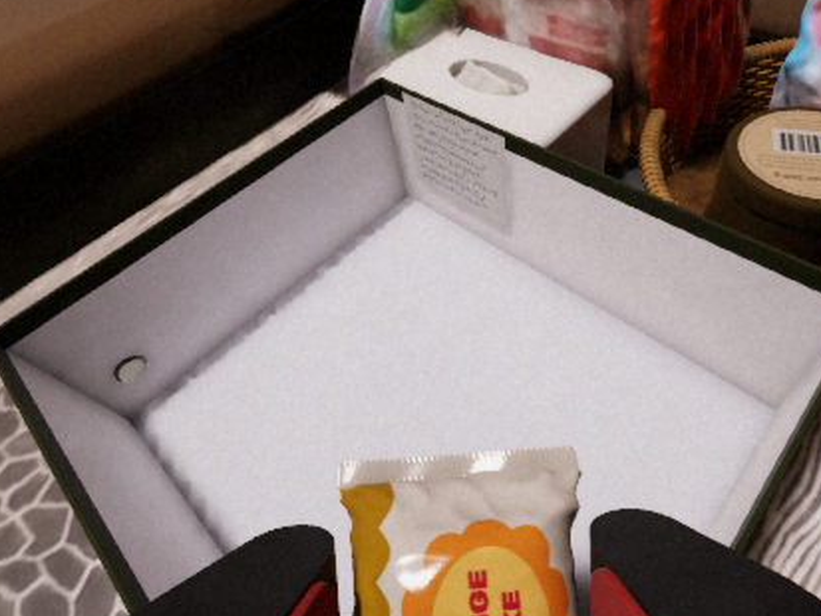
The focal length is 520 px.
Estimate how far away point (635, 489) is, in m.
0.300
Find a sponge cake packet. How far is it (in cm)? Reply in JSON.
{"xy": [444, 585], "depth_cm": 12.9}
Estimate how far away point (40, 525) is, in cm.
32.9
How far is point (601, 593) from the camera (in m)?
0.122
